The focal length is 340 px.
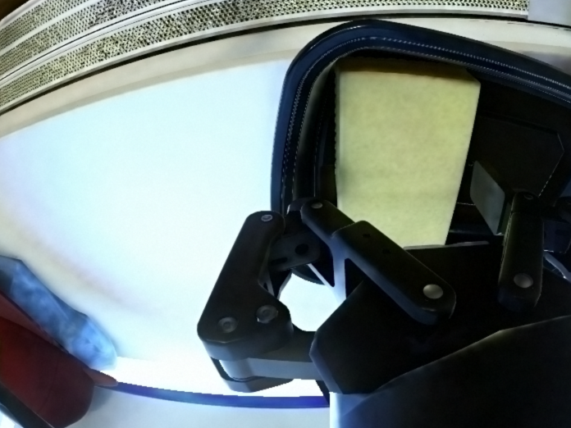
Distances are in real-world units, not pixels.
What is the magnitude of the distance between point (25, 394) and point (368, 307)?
429mm

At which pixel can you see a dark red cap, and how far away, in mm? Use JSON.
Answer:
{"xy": [40, 384], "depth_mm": 291}

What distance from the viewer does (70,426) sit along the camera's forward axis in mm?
384

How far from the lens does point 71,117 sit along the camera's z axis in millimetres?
179

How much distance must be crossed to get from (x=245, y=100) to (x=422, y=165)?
0.096m

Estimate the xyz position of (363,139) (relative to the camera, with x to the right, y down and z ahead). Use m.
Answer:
(0.035, -0.034, 0.147)

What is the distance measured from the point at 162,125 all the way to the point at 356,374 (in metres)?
0.167

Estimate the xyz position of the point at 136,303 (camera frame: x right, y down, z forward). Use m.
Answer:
(-0.159, 0.094, 0.323)

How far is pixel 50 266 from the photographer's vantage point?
300 mm

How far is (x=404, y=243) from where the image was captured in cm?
19.0

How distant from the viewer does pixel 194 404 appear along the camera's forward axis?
0.401m

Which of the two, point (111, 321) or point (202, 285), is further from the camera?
point (111, 321)

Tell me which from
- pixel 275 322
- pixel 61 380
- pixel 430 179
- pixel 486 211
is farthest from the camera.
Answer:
pixel 61 380

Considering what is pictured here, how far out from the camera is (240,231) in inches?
4.43

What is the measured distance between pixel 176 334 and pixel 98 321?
0.114 metres

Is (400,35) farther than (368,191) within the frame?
No

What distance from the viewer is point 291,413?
372mm

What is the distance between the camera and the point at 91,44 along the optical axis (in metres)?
0.308
